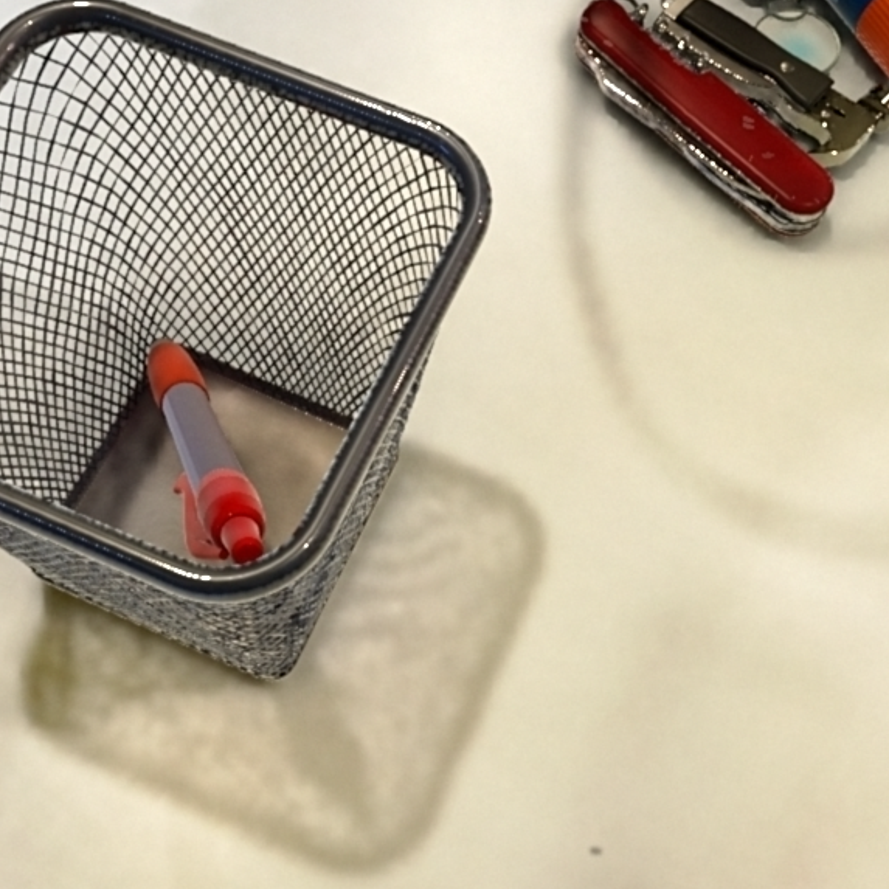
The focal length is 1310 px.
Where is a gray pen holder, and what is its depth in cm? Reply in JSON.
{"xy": [225, 608], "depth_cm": 23.7}
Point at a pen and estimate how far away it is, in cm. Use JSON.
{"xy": [216, 509], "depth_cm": 22.1}
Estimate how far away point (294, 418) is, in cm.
33.4
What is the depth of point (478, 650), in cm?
31.6
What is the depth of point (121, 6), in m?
0.24
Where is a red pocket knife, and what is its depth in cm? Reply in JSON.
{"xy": [686, 115], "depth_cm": 35.8}
